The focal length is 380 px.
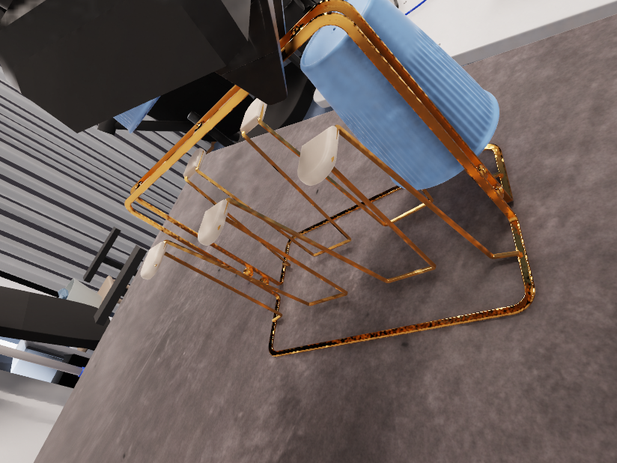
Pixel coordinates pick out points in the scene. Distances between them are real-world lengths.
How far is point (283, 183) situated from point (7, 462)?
35.30 inches

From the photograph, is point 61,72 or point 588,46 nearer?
point 61,72

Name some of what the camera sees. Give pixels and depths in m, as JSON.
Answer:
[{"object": "gold cup rack", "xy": [324, 160], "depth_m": 0.163}]

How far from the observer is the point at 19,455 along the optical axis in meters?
0.869

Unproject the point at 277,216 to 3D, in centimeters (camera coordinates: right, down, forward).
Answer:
(-4.0, -1.9, 48.5)

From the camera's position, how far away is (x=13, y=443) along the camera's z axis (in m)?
0.895

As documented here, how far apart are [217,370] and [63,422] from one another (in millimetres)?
503

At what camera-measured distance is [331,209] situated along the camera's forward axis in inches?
16.01

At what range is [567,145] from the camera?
250 mm

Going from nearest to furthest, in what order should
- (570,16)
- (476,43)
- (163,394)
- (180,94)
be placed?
(570,16)
(476,43)
(163,394)
(180,94)

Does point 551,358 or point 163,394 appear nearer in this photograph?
point 551,358

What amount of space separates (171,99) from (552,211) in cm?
137.7

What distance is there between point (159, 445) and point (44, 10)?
46.6cm

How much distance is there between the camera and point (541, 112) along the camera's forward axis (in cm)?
27.6

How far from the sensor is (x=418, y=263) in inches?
11.47

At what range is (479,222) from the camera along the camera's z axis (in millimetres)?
270

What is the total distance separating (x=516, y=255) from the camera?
236 mm

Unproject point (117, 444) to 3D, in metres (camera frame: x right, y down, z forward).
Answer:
(-0.252, 0.280, 0.505)
